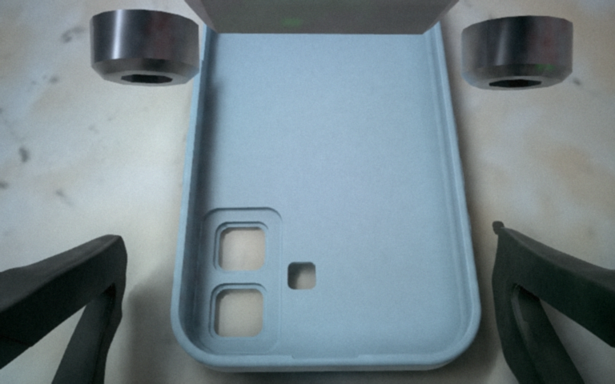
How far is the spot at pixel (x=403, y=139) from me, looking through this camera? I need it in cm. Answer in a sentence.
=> The spot at pixel (x=403, y=139) sits about 16.0 centimetres away.
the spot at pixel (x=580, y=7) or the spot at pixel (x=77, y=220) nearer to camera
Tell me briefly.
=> The spot at pixel (x=77, y=220), I think.
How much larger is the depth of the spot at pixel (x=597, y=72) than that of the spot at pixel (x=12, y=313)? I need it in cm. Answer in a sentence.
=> The spot at pixel (x=597, y=72) sits 8.5 centimetres further back.
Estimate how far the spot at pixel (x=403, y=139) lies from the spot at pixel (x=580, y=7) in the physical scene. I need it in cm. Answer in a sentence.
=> The distance is about 8.1 centimetres.
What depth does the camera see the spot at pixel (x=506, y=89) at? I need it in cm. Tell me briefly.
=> Roughly 3.1 centimetres.
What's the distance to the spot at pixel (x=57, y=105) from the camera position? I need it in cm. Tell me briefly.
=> Approximately 17.3 centimetres.
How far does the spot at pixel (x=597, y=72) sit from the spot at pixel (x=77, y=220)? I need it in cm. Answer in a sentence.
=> They're about 16.4 centimetres apart.
